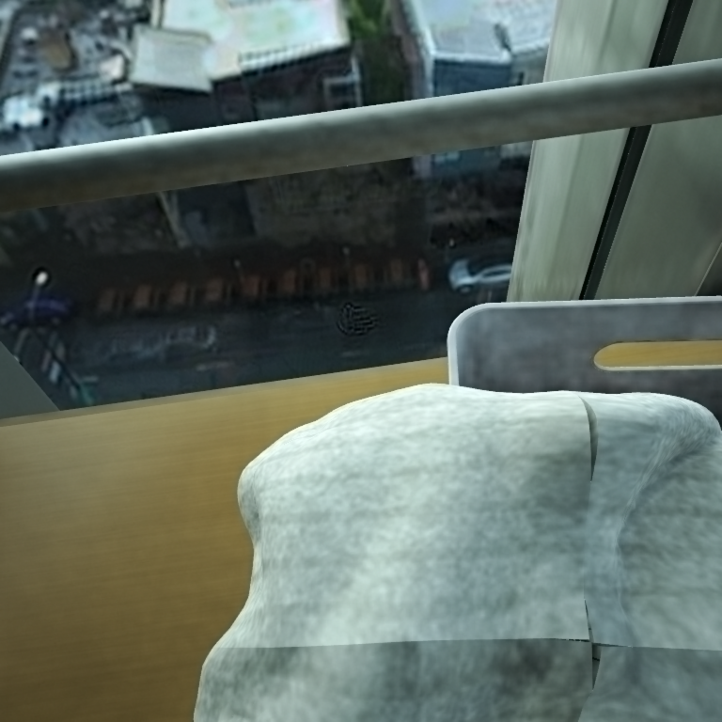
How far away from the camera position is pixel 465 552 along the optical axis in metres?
0.117

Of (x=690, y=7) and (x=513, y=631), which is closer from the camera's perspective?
(x=513, y=631)

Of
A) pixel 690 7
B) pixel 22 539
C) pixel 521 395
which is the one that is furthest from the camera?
pixel 690 7

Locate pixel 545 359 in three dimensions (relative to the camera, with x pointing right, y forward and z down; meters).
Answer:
(0.117, 0.438, -0.001)

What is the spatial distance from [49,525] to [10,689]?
0.364 feet

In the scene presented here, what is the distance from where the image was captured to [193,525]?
1.662 ft

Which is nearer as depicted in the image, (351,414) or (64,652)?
(351,414)

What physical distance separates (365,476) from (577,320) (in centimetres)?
31.0

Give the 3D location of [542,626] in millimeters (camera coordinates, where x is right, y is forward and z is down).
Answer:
(30, 113, 43)

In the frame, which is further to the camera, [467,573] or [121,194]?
[121,194]

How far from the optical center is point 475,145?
0.487 meters

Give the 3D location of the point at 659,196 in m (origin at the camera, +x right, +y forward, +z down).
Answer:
(0.287, 0.666, -0.158)

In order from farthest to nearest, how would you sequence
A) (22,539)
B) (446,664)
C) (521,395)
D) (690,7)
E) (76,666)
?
(690,7) → (22,539) → (76,666) → (521,395) → (446,664)

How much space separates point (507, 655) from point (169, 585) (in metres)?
0.416

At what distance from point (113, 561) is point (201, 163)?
0.943ft

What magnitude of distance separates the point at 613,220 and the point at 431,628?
0.756 m

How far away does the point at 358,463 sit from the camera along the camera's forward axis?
0.428ft

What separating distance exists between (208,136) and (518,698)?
0.434m

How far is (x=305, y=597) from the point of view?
11.9 cm

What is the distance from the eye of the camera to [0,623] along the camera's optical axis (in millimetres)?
475

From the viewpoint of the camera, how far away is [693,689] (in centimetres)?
11.6

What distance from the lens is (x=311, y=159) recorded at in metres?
0.478

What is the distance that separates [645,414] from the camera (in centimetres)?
12.6
